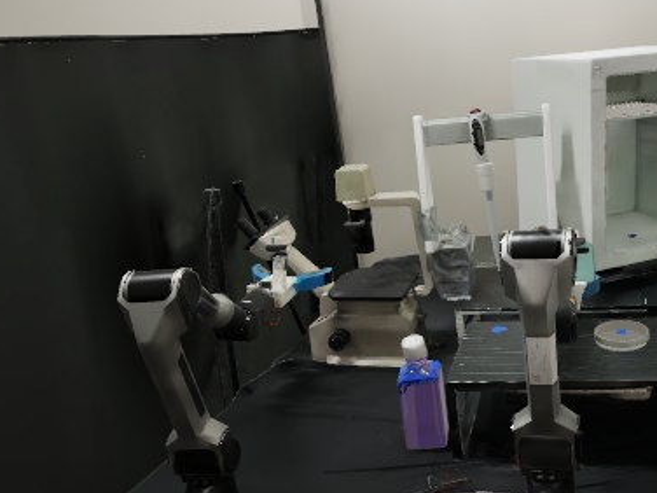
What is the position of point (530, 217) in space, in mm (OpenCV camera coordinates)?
(489, -69, 1591)

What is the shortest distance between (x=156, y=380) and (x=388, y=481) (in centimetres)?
40.5

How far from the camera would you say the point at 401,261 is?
230.0 cm

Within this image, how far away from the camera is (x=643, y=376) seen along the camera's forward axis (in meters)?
0.983

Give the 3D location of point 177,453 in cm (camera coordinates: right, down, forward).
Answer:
(-23.2, 32.8, 110.7)

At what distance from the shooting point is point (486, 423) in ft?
4.011

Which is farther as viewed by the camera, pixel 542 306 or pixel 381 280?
pixel 381 280

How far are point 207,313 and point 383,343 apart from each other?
0.502 m

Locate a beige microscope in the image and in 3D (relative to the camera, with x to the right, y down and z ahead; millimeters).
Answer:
(376, 296), at (107, 110, 1464)

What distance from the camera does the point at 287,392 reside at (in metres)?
1.490

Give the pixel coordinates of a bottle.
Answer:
[427,401]

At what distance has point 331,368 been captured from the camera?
1.579 meters

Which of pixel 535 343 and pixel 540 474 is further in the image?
pixel 540 474

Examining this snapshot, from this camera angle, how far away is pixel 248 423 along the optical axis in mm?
1394

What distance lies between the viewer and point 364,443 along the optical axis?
1.241 m

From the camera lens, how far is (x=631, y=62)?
1258 millimetres

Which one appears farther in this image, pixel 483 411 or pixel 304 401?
pixel 304 401

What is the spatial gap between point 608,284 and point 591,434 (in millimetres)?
341

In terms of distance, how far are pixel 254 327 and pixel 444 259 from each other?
0.428 m
